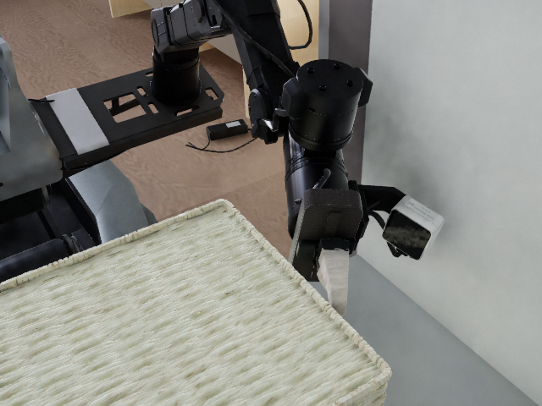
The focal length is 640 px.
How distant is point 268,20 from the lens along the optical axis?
663mm

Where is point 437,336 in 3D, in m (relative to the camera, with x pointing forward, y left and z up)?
(0.636, -0.166, -0.133)

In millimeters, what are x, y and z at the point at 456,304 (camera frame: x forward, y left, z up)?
(618, -179, -98)

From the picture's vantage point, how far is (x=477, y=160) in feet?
1.729

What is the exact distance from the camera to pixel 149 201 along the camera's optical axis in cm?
172.7

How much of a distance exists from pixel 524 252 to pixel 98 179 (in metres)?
1.002

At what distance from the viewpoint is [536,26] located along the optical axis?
436 mm

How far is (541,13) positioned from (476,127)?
0.359ft

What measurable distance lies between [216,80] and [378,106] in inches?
69.86

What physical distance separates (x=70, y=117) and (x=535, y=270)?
811mm

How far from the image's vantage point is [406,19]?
0.539m

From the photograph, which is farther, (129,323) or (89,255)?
(89,255)

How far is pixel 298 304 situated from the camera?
1.606ft

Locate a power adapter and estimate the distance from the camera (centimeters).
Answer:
(223,128), 197.8 centimeters

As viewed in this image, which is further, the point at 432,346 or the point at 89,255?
the point at 432,346

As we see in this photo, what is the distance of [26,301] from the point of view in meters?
0.497

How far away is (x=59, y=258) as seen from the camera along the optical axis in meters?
1.188

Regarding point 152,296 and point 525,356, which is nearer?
point 152,296
